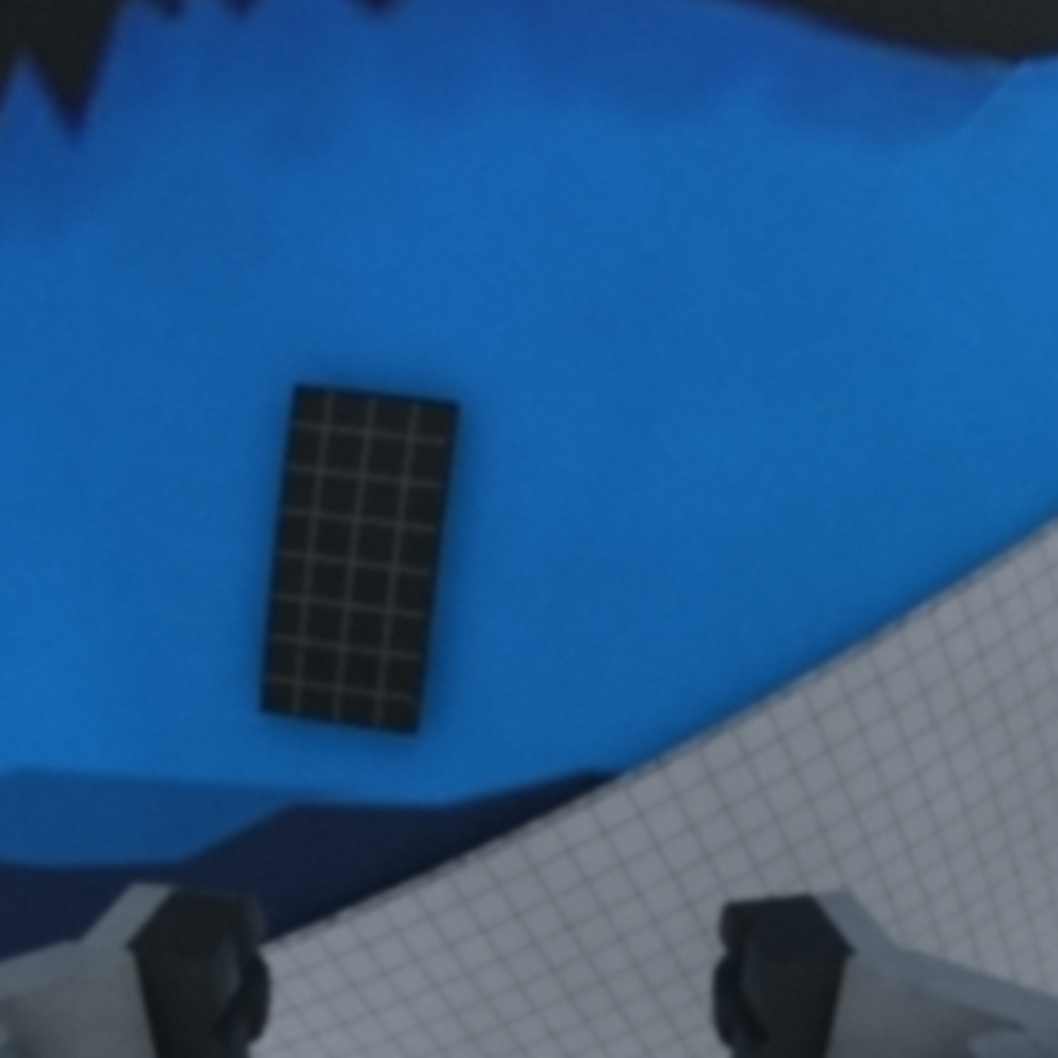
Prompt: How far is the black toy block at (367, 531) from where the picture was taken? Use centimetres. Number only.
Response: 15.0

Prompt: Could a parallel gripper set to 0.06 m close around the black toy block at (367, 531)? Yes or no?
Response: Yes.

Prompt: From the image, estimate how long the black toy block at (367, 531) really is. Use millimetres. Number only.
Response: 62

